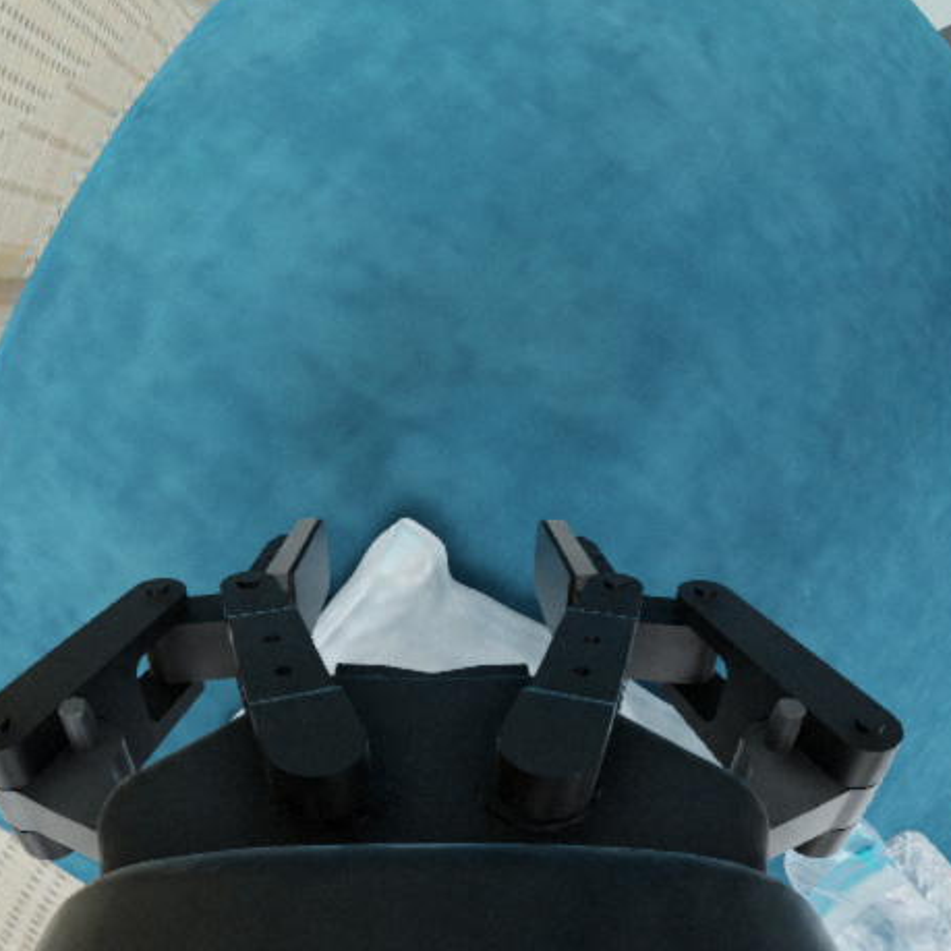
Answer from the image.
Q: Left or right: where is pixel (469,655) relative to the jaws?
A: right
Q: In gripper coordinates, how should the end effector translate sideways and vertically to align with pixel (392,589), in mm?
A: 13 millimeters to the left, 23 millimeters down
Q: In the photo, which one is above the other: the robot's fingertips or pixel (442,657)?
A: the robot's fingertips
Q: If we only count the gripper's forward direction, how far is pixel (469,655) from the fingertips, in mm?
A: around 17 millimeters
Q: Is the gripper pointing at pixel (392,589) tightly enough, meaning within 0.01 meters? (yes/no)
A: no
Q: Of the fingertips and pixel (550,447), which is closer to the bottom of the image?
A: the fingertips
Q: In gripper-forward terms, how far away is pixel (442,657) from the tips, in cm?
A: around 1.5 centimeters
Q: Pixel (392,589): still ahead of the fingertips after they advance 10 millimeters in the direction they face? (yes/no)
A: yes
